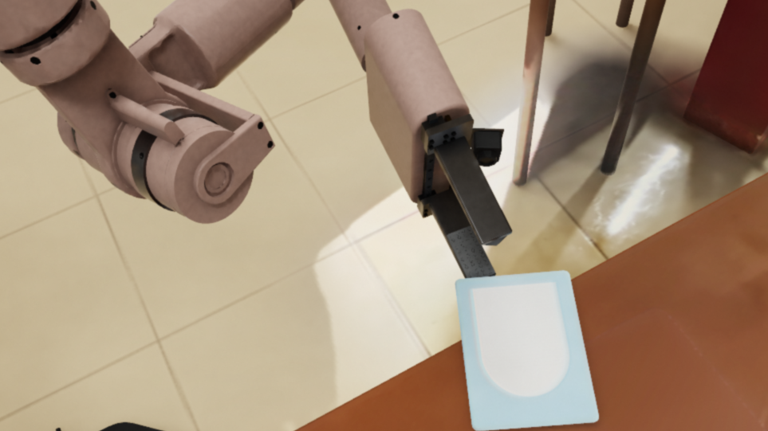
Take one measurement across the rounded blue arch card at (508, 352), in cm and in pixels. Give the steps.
Real size: about 9.7 cm
Edge pixels: (464, 358), (583, 343)
Size in the image = sqrt((583 - 464)^2 + (358 - 343)^2) = 120 px
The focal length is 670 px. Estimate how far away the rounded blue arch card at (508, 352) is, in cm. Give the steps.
Distance from the camera = focal length * real size / size in the image = 670 * 9.7 / 120 = 54.2 cm
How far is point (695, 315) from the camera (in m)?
0.55
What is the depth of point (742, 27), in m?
1.39
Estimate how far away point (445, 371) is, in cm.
53.4
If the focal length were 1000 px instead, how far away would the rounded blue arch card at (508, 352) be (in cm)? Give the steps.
Distance from the camera = focal length * real size / size in the image = 1000 * 9.7 / 120 = 80.8 cm
